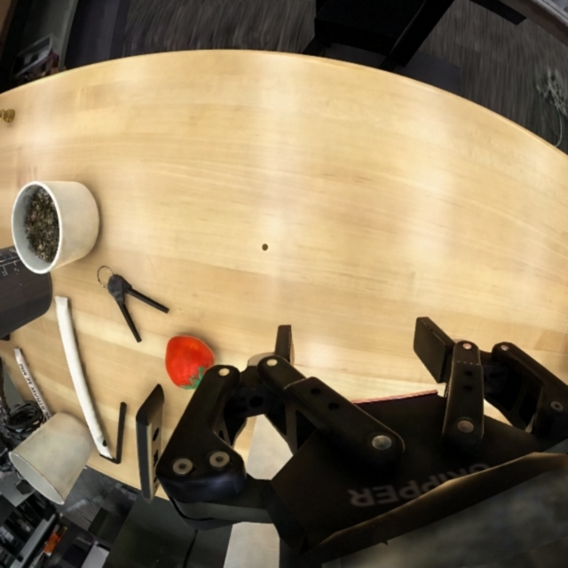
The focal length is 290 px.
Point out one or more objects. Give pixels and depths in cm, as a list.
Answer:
- white container (46, 219): 19.0 cm
- long white tube (59, 304): 25.3 cm
- black rod (120, 437): 30.8 cm
- long dark block (147, 439): 25.1 cm
- white tub (58, 446): 25.7 cm

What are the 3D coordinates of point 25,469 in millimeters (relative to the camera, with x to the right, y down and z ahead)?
(-376, 270, 237)

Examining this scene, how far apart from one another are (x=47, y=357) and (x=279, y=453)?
331 millimetres

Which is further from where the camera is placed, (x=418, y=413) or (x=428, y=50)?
(x=428, y=50)

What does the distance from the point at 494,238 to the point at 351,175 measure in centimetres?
13.9

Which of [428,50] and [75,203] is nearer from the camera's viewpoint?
[75,203]

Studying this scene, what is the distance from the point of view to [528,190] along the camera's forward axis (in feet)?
0.613

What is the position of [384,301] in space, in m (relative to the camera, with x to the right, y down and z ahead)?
(0.083, 0.014, 0.229)

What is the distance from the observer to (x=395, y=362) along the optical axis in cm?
24.5

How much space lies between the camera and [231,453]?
67 millimetres

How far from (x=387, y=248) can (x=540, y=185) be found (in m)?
0.173

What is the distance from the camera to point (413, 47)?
680mm

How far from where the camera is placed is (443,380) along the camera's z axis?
4.73 inches

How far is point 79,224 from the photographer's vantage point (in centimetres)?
19.7

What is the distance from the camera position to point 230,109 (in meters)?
0.195

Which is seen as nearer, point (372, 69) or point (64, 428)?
point (372, 69)

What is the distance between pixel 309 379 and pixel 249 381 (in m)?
0.029

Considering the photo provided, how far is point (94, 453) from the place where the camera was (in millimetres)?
345
